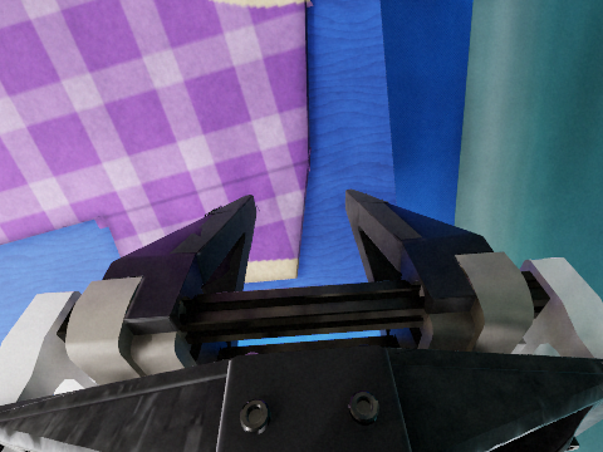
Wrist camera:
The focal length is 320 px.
<question>From where the camera is, is the spot at (388, 3) the more distant one compared to the spot at (367, 256)?
A: No
B: Yes</question>
<answer>B</answer>
<question>How far apart, point to point, are the spot at (367, 256) and the spot at (244, 304)?
A: 0.062 metres
B: 0.020 metres
C: 0.035 metres</question>
<answer>A</answer>
<question>Say the depth of the spot at (244, 304).
A: 0.063 metres
B: 0.132 metres
C: 0.091 metres
D: 0.190 metres</question>
<answer>C</answer>
